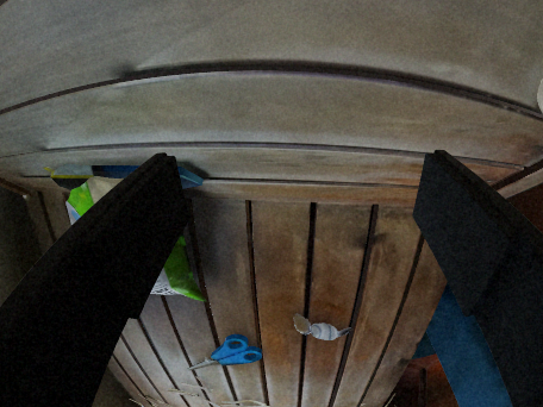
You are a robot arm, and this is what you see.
**Question:** Should the jaws be shifted right to match up with the blue scissors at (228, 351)? Return a boolean.
**Answer:** False

**Question:** Measured only along the gripper's pointing direction, how far away from the fingertips is the wrapped candy (millimeters)?
**Answer:** Roughly 104 millimetres.

**Question:** Tell me how to nudge the arm so it's aiming right at the wrapped candy. I need it in millimeters.
**Answer:** 17 millimetres to the right and 254 millimetres down.

**Question:** Find the offset of the surface at (236, 357) from the fingertip point, expressed in the gripper frame. I need it in millimeters.
**Answer:** 95 millimetres to the left, 329 millimetres down and 98 millimetres forward.

**Question:** Is the surface at (79, 169) less than 99 millimetres from the gripper's fingertips? Return a boolean.
**Answer:** False

**Question:** Where does the surface at (72, 177) sit laterally compared with the fingertips (millimeters)?
**Answer:** 198 millimetres to the left.

